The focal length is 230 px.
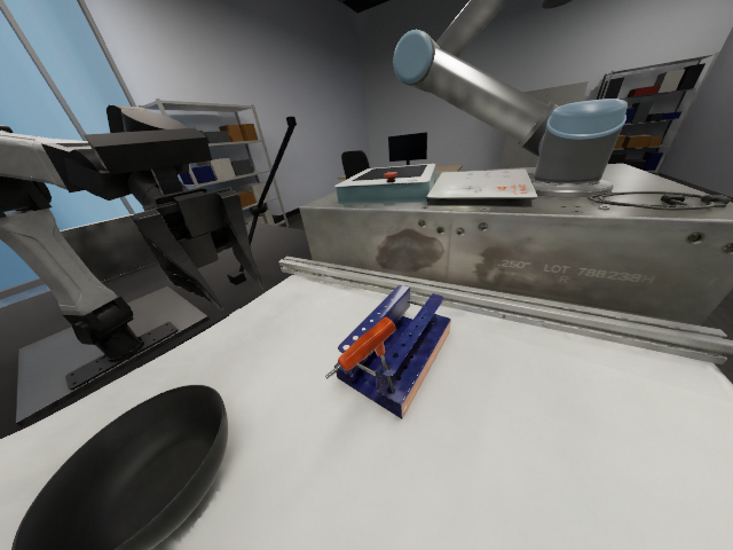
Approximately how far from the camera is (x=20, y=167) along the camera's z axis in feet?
1.003

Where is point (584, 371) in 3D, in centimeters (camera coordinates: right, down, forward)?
(32.9, 14.6, 34.6)

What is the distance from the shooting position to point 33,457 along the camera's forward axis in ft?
0.985

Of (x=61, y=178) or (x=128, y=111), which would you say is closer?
(x=128, y=111)

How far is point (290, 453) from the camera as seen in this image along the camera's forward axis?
295 mm

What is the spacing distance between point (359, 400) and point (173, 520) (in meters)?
0.218

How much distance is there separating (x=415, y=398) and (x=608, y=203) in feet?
1.460

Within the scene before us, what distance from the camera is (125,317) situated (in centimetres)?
51.5

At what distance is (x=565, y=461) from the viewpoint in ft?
0.849

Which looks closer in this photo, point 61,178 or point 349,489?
point 349,489

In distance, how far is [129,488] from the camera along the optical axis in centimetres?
27.7

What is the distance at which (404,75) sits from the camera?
23.35 inches

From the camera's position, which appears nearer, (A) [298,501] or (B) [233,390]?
(A) [298,501]

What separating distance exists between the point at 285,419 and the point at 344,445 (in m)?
0.096

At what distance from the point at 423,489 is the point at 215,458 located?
0.752 ft

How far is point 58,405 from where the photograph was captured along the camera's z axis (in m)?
0.461

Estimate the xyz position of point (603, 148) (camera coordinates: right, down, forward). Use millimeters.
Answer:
(428, -229, 414)

